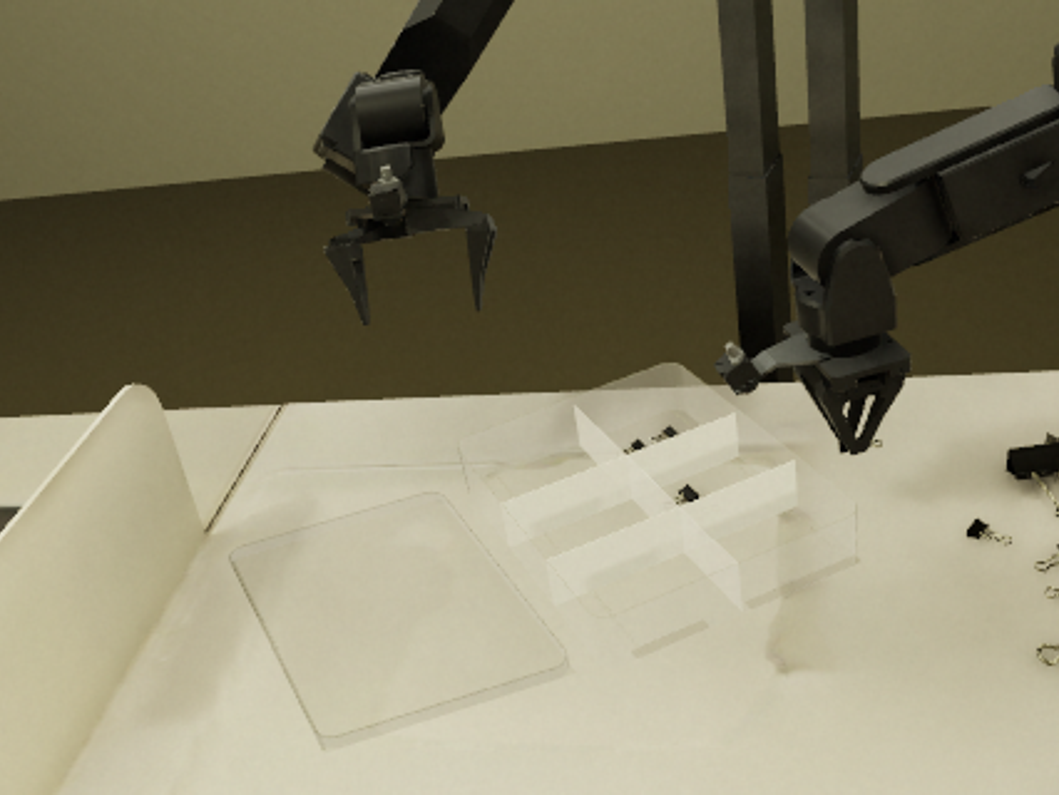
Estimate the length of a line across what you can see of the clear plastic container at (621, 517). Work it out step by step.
Actual span ≈ 25.7 cm
Edge pixels: (521, 561), (785, 447)
Span in pixels = sqrt((785 - 521)^2 + (561 - 447)^2) = 288 px
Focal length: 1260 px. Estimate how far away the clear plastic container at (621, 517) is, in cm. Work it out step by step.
Distance from the camera = focal length * actual span / span in pixels = 1260 * 25.7 / 288 = 112.4 cm
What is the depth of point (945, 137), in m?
0.933
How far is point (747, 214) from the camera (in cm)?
148.1
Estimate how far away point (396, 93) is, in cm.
107.7
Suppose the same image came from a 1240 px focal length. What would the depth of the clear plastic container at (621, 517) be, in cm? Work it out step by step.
Distance from the camera = focal length * actual span / span in pixels = 1240 * 25.7 / 288 = 110.7 cm
